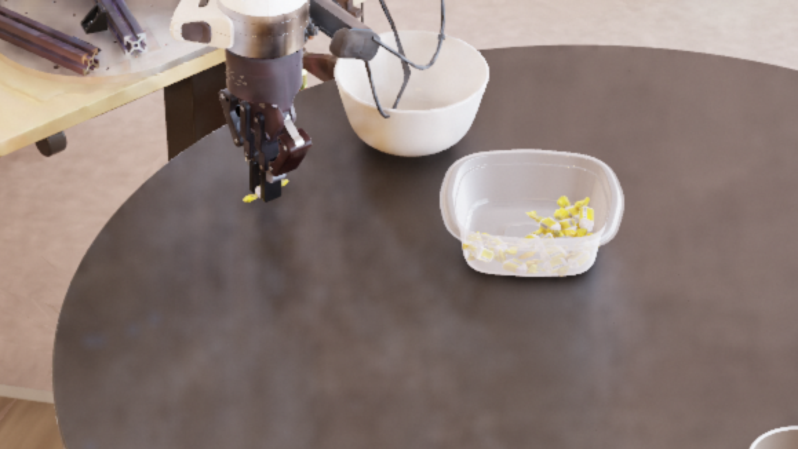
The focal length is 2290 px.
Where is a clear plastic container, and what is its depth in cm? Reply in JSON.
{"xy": [509, 193], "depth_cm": 233.3}
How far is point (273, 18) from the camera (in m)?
2.15
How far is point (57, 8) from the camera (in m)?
2.65
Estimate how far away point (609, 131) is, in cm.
243.8
